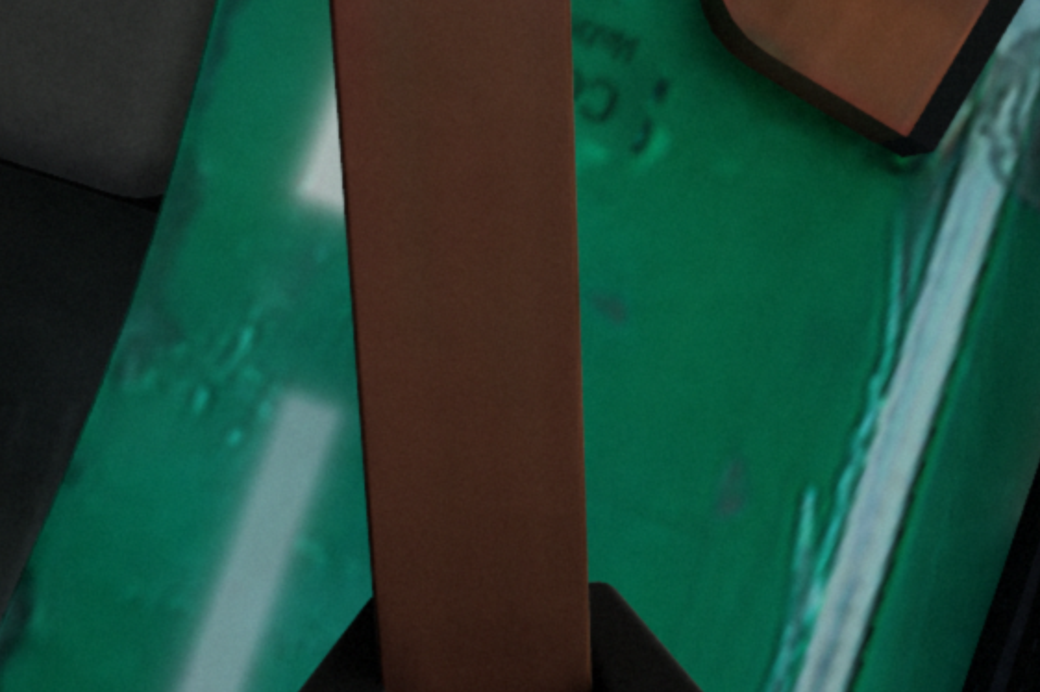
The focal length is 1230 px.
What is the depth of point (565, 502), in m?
0.085
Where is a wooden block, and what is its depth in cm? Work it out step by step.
Position in the image: (419, 8)
Edges: (348, 258), (579, 251)
Size in pixels = sqrt((579 - 348)**2 + (258 - 251)**2) = 231 px
Real size ~ 1.5 cm
Distance = focal length * real size / size in pixels = 1230 * 1.5 / 231 = 8.0 cm
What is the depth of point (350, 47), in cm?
7.8
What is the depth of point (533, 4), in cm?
7.7
